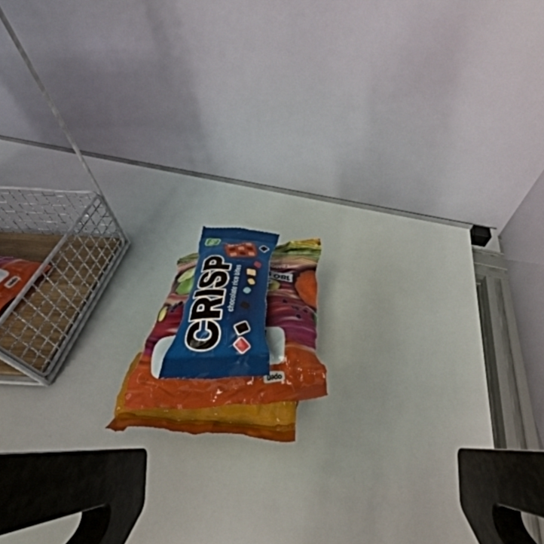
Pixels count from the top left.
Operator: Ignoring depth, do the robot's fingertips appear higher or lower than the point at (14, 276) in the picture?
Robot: lower
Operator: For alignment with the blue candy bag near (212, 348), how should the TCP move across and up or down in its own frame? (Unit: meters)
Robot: left by 0.056 m / up by 0.021 m
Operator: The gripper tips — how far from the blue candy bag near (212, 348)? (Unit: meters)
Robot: 0.120 m
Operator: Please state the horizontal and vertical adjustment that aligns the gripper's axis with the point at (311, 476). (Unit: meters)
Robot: right by 0.006 m / down by 0.091 m
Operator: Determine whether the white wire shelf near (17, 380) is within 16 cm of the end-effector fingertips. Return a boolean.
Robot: false
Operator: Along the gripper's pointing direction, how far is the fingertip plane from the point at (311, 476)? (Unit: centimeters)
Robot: 18.4 cm
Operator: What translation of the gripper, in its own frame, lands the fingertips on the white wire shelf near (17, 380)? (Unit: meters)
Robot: left by 0.271 m / down by 0.019 m / forward by 0.212 m
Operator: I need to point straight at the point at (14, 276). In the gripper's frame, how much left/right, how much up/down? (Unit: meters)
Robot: left by 0.317 m / up by 0.085 m
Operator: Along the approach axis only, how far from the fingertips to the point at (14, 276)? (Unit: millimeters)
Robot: 245 mm
